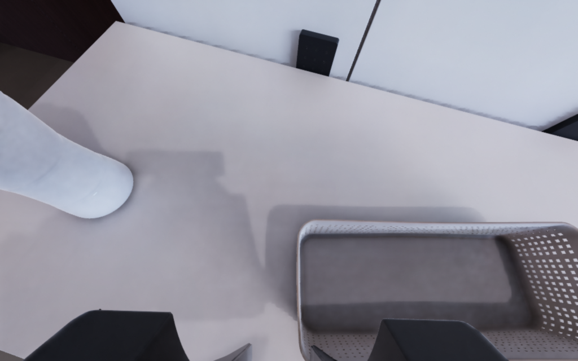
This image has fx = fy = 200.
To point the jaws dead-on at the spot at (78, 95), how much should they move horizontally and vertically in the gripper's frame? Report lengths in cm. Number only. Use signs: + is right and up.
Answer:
-27.4, +19.0
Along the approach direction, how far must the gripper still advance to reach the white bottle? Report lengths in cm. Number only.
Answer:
3.6
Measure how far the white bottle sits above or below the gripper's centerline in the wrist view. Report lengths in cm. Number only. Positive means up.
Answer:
+10.9
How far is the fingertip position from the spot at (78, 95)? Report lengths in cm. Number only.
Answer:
37.8
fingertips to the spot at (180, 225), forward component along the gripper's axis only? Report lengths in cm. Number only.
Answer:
9.5
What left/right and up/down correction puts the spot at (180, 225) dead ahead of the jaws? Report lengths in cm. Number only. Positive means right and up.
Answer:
-11.0, +4.3
